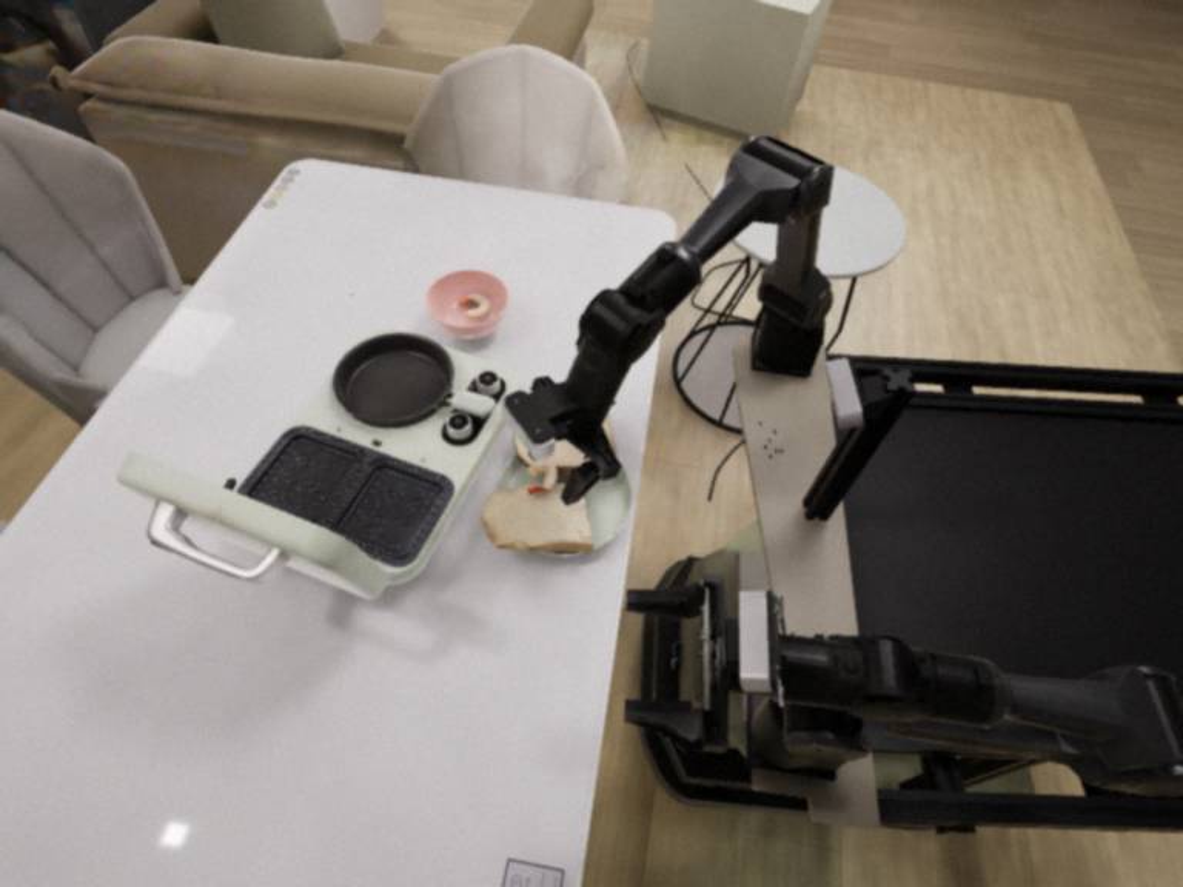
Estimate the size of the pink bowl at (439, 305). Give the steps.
True size: about 12.9 cm
Opposite edges: (425, 304), (507, 304)
Size in the image = 507 - 425 = 82 px
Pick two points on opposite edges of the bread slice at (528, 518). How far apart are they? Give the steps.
True size: about 13.6 cm
Opposite edges: (480, 518), (588, 518)
Size in the image = 588 - 480 = 108 px
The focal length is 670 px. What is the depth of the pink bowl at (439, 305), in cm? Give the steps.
Depth = focal length * true size / size in the image = 670 * 12.9 / 82 = 105.4 cm
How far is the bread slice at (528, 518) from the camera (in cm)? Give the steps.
Depth = focal length * true size / size in the image = 670 * 13.6 / 108 = 84.4 cm
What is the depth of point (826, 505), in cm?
89.9
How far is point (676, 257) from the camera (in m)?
0.663
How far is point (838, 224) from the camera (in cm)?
158.4
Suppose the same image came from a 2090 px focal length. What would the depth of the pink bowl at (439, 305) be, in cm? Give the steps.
Depth = focal length * true size / size in the image = 2090 * 12.9 / 82 = 328.8 cm
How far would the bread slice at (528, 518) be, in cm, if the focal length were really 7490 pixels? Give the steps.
Depth = focal length * true size / size in the image = 7490 * 13.6 / 108 = 943.2 cm
